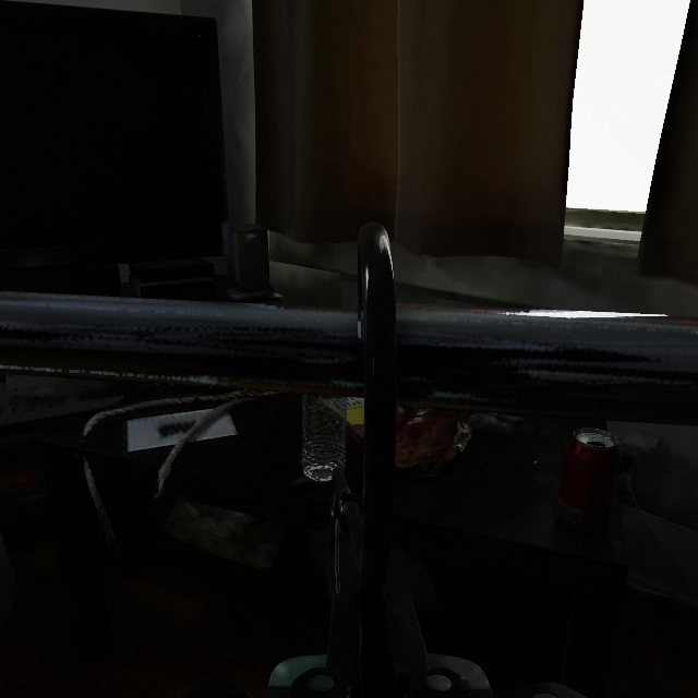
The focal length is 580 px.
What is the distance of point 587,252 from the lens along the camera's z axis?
120.5 cm

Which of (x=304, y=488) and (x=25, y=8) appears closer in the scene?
(x=304, y=488)

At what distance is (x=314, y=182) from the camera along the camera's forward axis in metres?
1.436

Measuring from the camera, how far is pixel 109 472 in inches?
36.74

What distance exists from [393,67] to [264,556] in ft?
3.513

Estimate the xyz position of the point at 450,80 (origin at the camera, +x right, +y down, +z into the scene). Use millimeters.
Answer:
(200, -526, 1135)

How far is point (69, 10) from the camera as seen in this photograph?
1353mm

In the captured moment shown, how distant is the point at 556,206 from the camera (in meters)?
1.111

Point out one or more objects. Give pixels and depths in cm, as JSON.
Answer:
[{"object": "white rope", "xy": [108, 543], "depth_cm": 87.7}, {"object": "black clothes hanger", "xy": [380, 441], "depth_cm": 10.8}, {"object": "red soda can", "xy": [575, 495], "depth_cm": 74.7}]

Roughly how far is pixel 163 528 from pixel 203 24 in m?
1.221

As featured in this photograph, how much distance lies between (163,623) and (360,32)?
1323 mm

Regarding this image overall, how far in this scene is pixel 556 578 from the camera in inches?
28.72

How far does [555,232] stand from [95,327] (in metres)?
1.115

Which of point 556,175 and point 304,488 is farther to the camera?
point 556,175

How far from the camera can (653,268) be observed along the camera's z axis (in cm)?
103.9

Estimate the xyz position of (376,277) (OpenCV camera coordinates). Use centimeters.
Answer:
(0.5, -1.3, 10.7)

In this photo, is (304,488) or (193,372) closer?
(193,372)

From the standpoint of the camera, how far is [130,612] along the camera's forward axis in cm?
120.1
